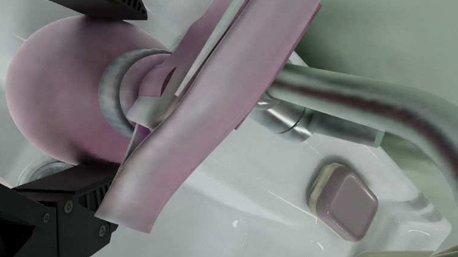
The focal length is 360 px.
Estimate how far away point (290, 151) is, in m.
0.410
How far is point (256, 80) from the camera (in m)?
0.087
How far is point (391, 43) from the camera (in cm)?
42.1
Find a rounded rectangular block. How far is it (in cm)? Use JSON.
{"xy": [322, 182], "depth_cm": 42.5}
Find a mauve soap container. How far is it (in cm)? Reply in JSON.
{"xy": [341, 202], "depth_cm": 42.4}
